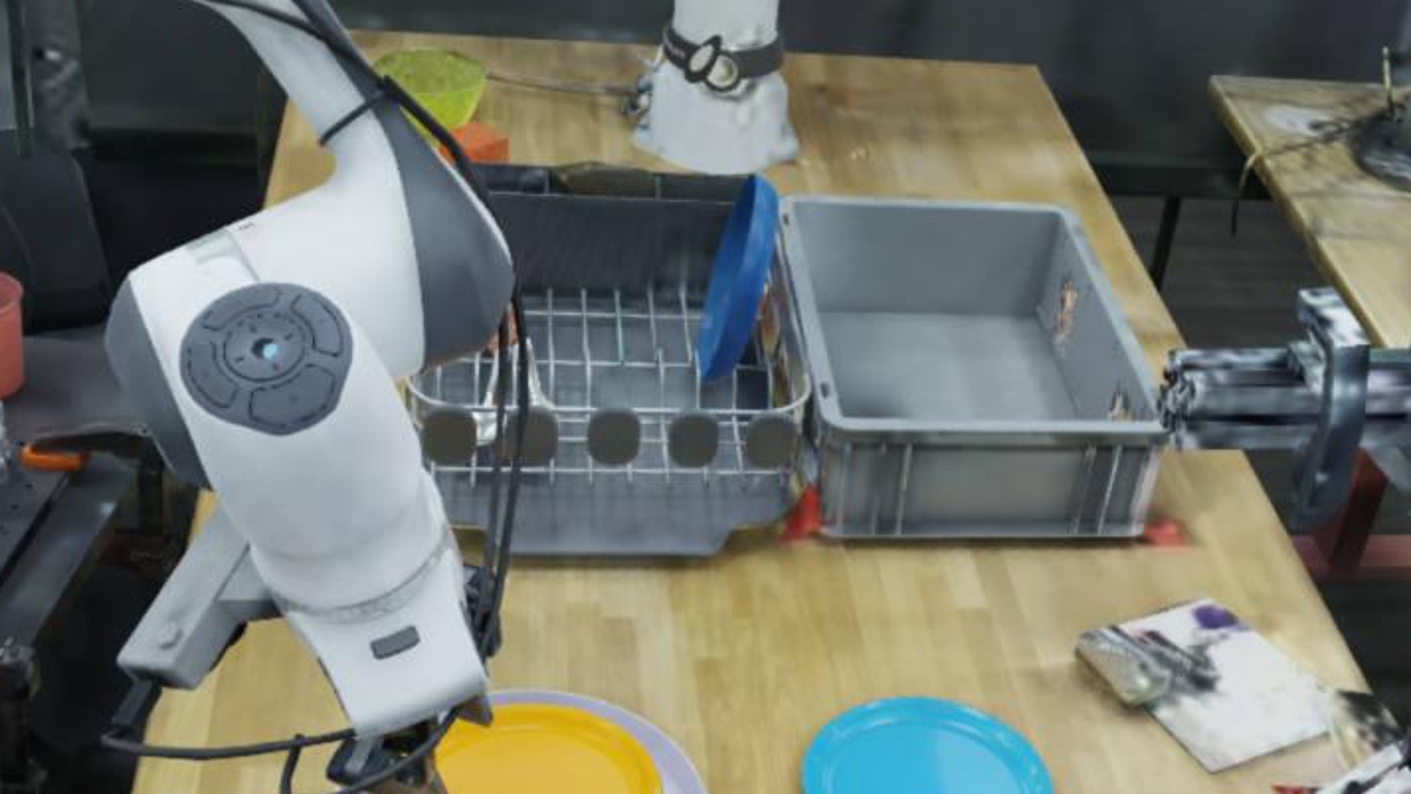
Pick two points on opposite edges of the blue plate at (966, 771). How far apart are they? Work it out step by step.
Physical span ≈ 17.7 cm
Opposite edges: (803, 788), (1052, 788)
Apparent span = 1052 - 803 = 249 px
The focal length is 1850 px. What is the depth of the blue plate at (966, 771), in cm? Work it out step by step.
Distance = focal length × physical span / apparent span = 1850 × 17.7 / 249 = 131.5 cm
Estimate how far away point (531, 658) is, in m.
1.36
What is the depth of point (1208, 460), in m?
1.70
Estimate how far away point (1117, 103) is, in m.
2.57
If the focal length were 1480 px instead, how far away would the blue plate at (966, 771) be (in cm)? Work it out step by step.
Distance = focal length × physical span / apparent span = 1480 × 17.7 / 249 = 105.2 cm
